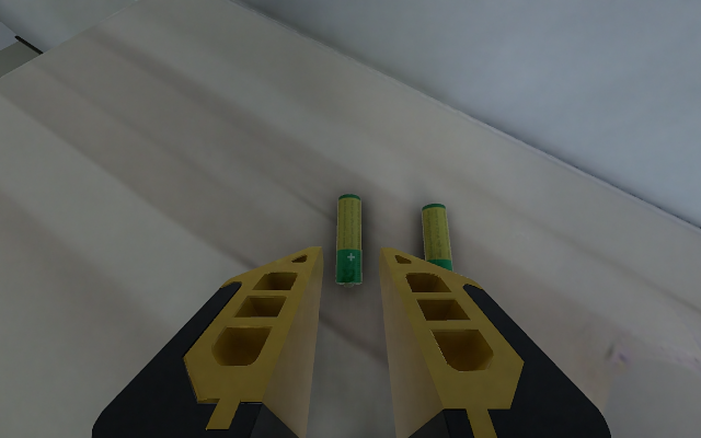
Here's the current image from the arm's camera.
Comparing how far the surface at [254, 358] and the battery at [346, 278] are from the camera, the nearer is the surface at [254, 358].
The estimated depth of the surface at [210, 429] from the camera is 0.035 m.
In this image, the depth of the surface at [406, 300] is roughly 0.062 m.
